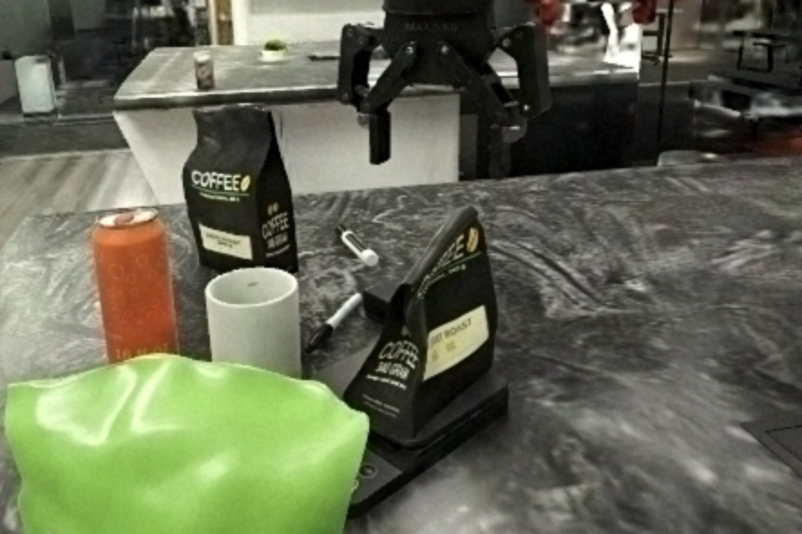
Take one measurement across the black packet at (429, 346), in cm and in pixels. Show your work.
Real size ≈ 16.0 cm
Opposite edges: (374, 427), (489, 262)
Apparent size = √((489 − 374)² + (427 − 262)²) = 201 px
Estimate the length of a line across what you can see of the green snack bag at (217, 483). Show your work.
Real size ≈ 14.5 cm
Opposite edges: (22, 483), (354, 483)
Apparent size = 354 − 22 = 332 px
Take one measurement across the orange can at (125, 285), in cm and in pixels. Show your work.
Real size ≈ 6.4 cm
Opposite edges: (98, 289), (171, 280)
Apparent size = √((171 − 98)² + (289 − 280)²) = 74 px
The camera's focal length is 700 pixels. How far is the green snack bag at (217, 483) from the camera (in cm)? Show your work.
Depth = focal length × real size ÷ apparent size = 700 × 14.5 ÷ 332 = 30.6 cm
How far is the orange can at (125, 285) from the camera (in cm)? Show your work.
Depth = focal length × real size ÷ apparent size = 700 × 6.4 ÷ 74 = 60.5 cm
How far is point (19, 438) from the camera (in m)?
0.298
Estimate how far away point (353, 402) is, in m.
0.546
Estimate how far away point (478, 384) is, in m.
0.581
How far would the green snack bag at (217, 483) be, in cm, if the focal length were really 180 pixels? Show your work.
Depth = focal length × real size ÷ apparent size = 180 × 14.5 ÷ 332 = 7.9 cm
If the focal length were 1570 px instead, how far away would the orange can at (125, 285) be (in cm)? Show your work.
Depth = focal length × real size ÷ apparent size = 1570 × 6.4 ÷ 74 = 135.8 cm
